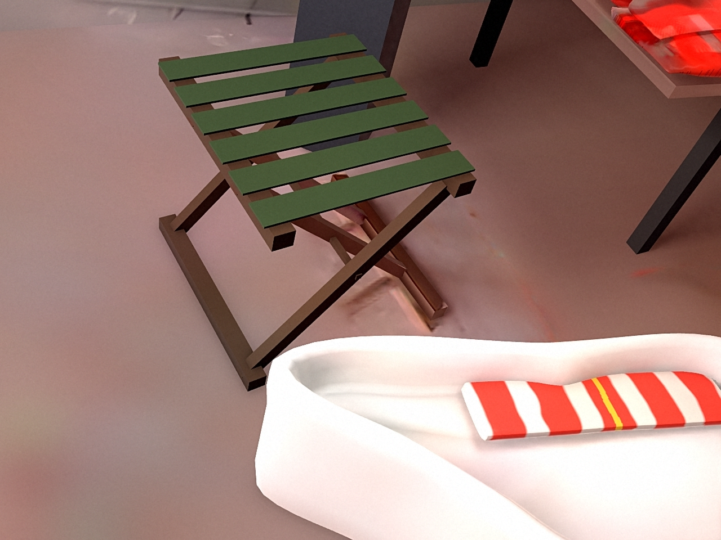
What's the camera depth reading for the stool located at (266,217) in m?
0.733 m
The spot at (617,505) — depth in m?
0.747 m
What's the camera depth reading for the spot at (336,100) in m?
0.886 m
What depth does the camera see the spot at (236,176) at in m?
0.763 m
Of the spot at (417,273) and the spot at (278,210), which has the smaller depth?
The spot at (278,210)
